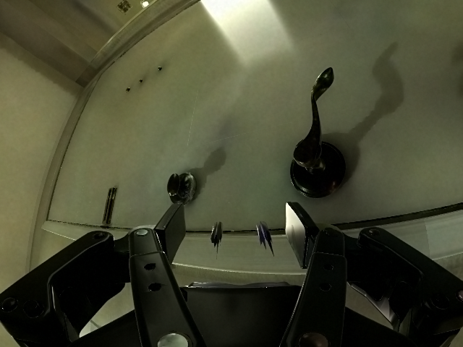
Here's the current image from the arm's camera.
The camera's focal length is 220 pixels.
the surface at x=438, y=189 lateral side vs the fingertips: right
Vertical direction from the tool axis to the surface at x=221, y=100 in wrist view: up
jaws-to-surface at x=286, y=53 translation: right 9.4 centimetres, up 19.2 centimetres, forward 24.4 centimetres
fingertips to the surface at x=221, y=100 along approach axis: 26.0 centimetres
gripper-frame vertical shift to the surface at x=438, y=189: up 0.5 centimetres
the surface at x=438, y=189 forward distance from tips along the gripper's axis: 2.2 centimetres
